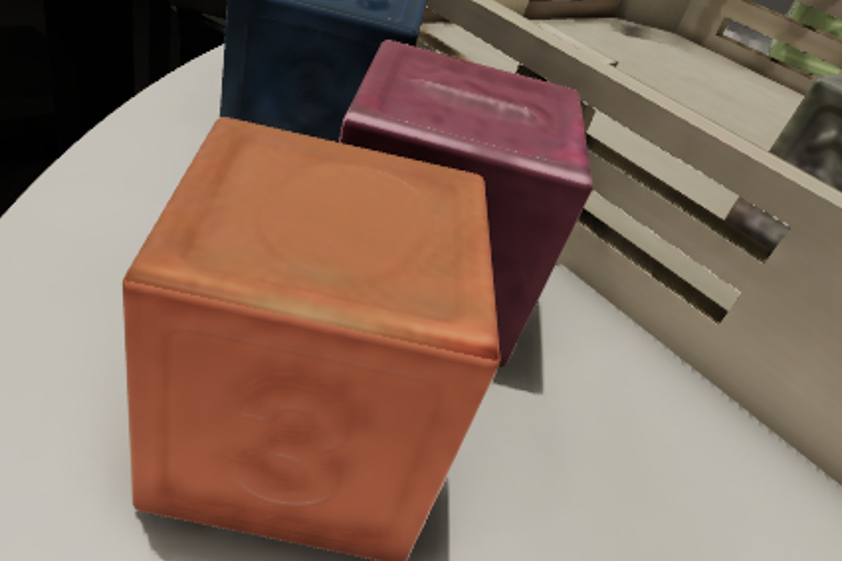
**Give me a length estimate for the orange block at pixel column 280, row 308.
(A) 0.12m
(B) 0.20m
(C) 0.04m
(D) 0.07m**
D

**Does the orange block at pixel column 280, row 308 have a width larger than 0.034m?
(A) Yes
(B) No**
A

